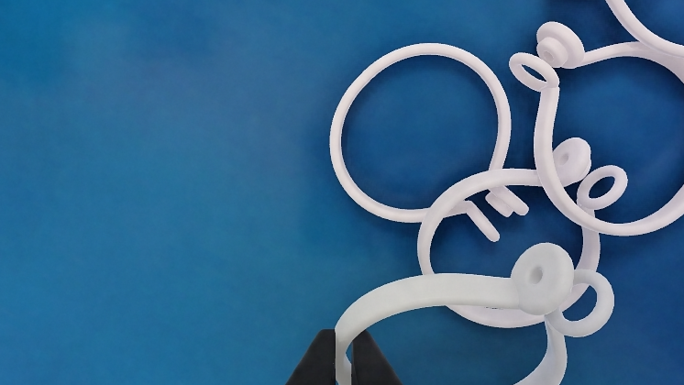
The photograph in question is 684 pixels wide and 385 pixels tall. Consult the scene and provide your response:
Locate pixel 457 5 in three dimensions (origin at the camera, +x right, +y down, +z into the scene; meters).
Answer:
(0.029, -0.047, 0.136)

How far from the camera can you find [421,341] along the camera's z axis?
163 mm

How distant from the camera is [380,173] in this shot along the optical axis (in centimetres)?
15.0

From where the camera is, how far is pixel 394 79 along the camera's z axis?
14.3 cm

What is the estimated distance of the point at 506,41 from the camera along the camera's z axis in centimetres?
13.7

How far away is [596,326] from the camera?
0.311 ft

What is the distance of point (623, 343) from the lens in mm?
156

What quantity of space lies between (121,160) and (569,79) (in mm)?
123

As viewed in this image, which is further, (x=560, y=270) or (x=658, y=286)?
(x=658, y=286)

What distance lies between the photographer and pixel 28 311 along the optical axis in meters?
0.17

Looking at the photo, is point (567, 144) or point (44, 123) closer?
point (567, 144)

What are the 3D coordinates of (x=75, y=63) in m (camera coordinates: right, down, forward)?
(-0.073, -0.035, 0.150)

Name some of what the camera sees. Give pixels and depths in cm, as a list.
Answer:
- white plastic ring [546, 274]: 9.4 cm

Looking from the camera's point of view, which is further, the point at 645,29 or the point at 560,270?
the point at 645,29

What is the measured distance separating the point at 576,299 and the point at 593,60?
62 mm

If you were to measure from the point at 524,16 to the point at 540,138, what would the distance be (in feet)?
0.11

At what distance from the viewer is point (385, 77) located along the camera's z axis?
143 millimetres

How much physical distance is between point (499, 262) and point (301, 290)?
0.06m
